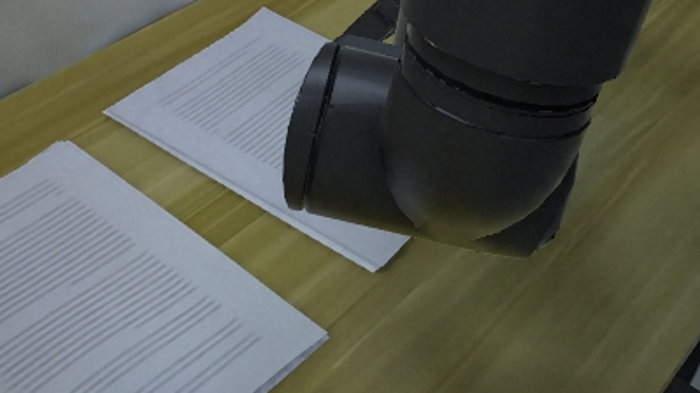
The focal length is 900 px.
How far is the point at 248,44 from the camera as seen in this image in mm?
888

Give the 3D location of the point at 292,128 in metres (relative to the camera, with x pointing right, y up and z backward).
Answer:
(-0.023, 0.027, -0.367)

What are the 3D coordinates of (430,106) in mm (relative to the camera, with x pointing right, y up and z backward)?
(28, 32, -315)

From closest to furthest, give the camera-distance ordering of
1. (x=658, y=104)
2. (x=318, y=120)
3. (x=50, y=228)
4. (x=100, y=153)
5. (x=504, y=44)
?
(x=504, y=44), (x=318, y=120), (x=50, y=228), (x=100, y=153), (x=658, y=104)

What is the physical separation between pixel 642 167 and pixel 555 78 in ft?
1.750

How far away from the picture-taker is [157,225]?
0.711m

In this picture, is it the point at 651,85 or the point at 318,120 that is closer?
the point at 318,120

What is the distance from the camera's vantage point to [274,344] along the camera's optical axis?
2.073 ft

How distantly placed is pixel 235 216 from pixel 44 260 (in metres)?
0.147

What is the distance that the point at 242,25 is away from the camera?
0.911 meters

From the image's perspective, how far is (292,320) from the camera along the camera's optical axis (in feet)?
2.125

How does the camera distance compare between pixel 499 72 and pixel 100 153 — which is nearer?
pixel 499 72

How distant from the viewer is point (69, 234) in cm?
70.1

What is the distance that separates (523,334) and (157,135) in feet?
1.169

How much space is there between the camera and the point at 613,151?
801 mm

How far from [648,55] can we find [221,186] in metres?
0.463

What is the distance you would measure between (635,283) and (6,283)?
1.547 ft

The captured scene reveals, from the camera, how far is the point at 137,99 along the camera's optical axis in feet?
2.693

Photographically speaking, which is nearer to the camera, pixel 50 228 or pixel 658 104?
pixel 50 228

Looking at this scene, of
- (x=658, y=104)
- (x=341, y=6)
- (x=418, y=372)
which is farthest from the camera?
(x=341, y=6)

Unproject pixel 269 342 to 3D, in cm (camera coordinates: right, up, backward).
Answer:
(-5.6, -10.3, -63.3)

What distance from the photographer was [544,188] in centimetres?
33.4

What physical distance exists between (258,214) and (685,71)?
0.466m
